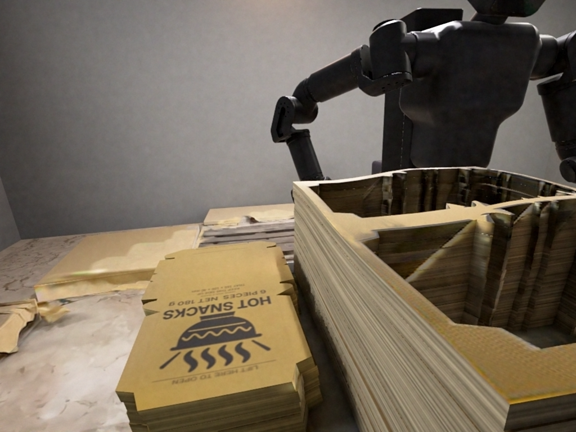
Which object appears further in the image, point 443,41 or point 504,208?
point 443,41

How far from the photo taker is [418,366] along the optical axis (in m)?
0.206

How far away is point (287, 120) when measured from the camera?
0.895 m

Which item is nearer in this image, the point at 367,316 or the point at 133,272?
the point at 367,316

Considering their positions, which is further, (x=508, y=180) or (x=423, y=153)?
(x=423, y=153)

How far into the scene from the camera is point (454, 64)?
0.708 meters

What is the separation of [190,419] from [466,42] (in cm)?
86.3

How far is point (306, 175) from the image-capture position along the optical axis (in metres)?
0.938

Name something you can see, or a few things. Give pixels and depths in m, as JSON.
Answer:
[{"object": "tan sheet", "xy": [140, 286], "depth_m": 2.002}]

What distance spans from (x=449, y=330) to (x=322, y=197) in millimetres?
433

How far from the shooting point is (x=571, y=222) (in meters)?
0.424

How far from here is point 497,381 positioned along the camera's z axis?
147mm

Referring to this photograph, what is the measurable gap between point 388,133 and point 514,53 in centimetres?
41.5

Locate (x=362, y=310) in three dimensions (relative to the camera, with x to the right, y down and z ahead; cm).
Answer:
(7.2, 9.2, 29.9)

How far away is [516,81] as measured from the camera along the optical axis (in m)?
0.744

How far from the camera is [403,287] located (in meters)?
0.233

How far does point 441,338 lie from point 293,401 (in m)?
0.206

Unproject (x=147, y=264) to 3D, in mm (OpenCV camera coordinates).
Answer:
(-990, 338, 2165)
